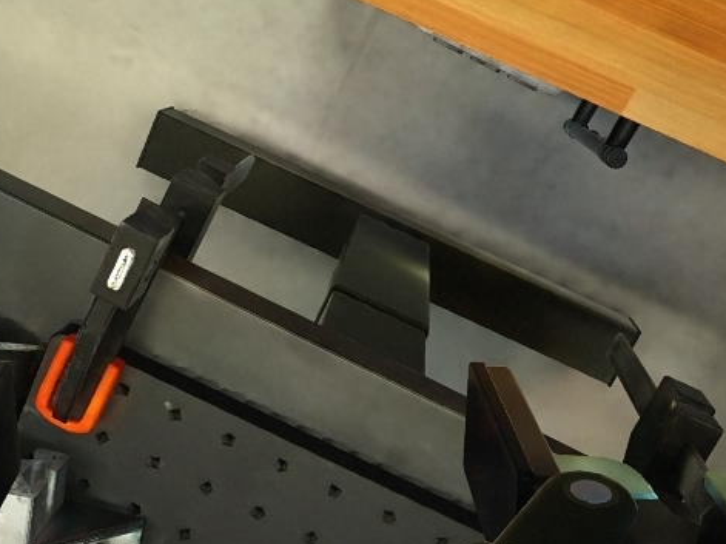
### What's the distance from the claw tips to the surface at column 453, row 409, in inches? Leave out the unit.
9

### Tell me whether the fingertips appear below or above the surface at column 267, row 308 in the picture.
below

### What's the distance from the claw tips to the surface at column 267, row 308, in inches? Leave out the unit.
9

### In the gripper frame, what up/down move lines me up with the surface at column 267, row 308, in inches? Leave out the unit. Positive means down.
3

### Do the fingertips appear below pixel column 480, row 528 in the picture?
no

